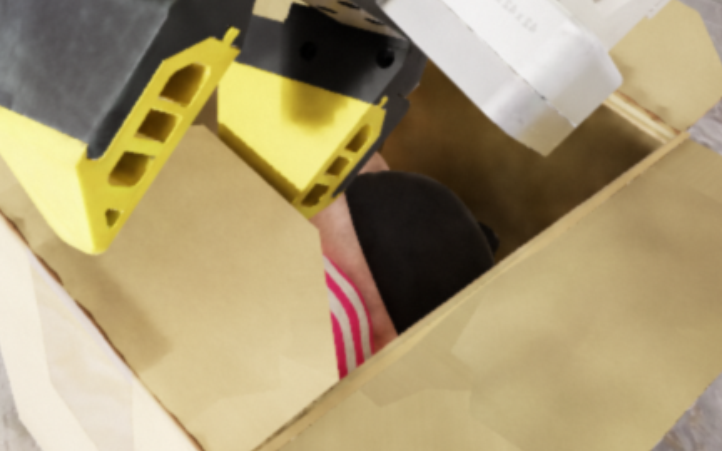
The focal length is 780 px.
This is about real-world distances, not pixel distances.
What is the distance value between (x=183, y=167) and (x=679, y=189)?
17.4 centimetres

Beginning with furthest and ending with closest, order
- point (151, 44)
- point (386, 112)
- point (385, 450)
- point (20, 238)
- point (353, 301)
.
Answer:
point (353, 301) > point (386, 112) > point (20, 238) > point (385, 450) > point (151, 44)

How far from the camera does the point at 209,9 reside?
155 millimetres

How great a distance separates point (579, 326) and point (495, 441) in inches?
1.99

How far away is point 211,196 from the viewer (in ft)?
0.760

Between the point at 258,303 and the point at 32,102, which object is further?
the point at 258,303

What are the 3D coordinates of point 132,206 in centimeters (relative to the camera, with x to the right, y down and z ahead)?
(-5.3, -0.5, 17.9)

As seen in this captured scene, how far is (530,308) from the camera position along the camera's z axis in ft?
0.766

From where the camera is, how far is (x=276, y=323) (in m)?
0.208

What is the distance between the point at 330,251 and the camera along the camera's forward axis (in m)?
0.342

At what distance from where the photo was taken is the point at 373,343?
340 millimetres

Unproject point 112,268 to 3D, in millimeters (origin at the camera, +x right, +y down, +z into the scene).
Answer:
(-69, 12, 212)

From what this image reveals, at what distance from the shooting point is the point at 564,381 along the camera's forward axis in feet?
0.701

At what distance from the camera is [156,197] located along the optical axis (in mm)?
229

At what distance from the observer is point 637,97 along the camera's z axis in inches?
12.93

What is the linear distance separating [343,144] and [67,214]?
90 millimetres

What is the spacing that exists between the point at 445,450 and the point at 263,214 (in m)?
0.085

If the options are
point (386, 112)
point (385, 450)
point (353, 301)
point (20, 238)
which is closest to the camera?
point (385, 450)

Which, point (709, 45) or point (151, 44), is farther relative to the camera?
point (709, 45)

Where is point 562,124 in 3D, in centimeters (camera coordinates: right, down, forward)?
(4.2, -2.1, 16.9)

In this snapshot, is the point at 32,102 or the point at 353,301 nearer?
the point at 32,102

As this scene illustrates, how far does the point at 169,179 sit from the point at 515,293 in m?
0.109

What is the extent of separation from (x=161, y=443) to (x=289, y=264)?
0.196ft
